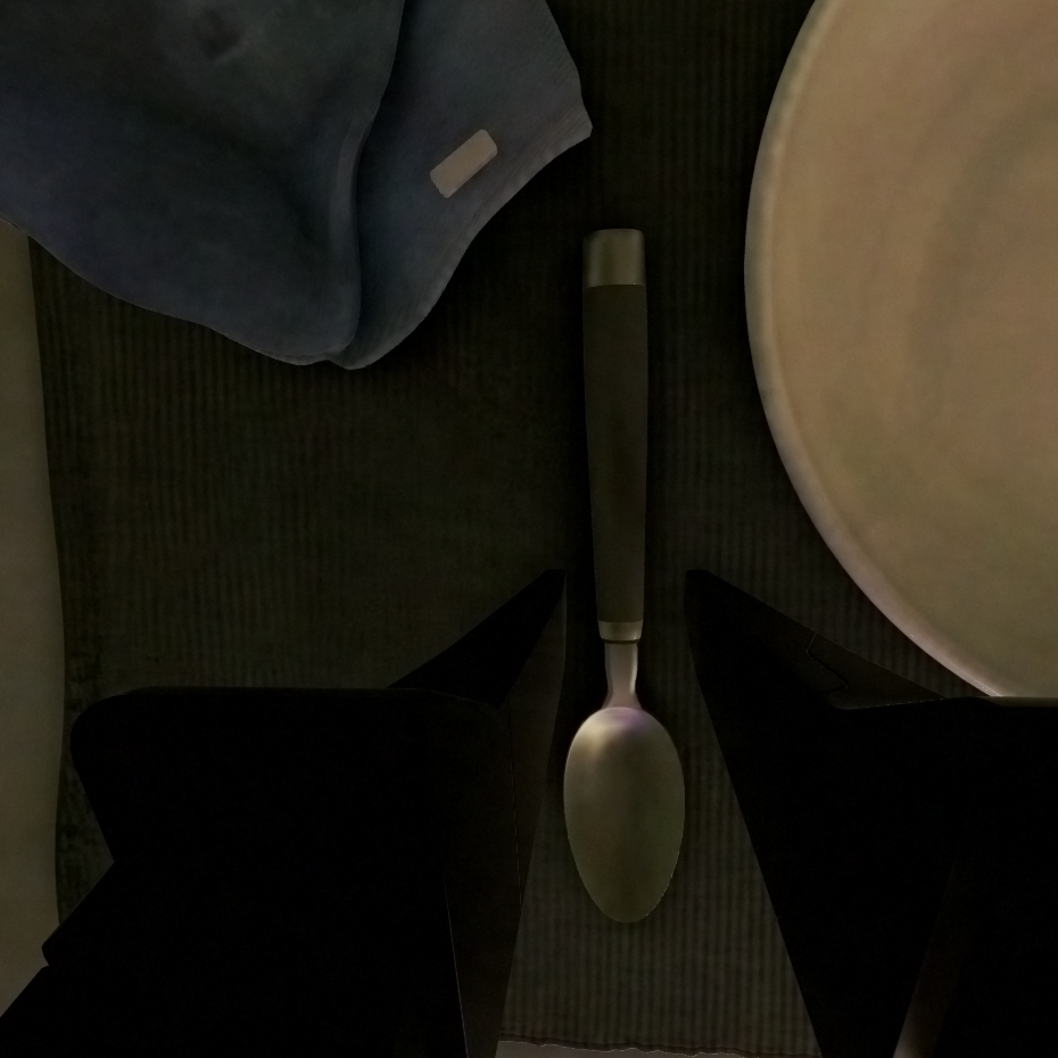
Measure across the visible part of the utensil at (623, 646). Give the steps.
Physical size ≈ 16.4 cm
Opposite edges: (623, 228), (623, 922)
Size in the image = 922 - 228 = 694 px
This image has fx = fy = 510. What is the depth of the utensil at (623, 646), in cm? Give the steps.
Distance = focal length × physical size / size in the image = 510 × 16.4 / 694 = 12.1 cm
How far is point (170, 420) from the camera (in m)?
0.130
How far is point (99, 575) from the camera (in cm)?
13.3
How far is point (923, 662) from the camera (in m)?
0.126
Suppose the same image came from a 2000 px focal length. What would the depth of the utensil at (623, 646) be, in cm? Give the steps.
Distance = focal length × physical size / size in the image = 2000 × 16.4 / 694 = 47.3 cm
